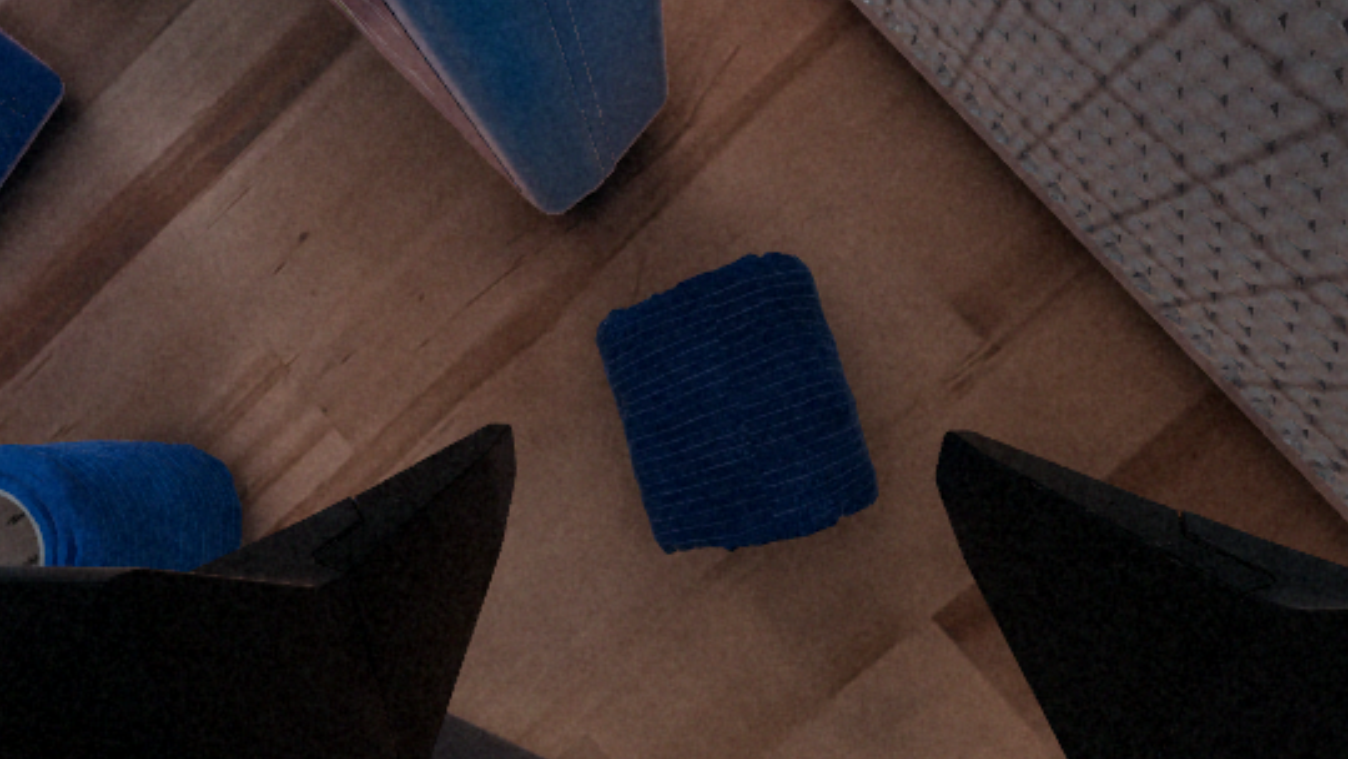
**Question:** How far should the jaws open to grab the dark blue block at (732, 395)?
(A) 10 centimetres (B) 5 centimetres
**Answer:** B

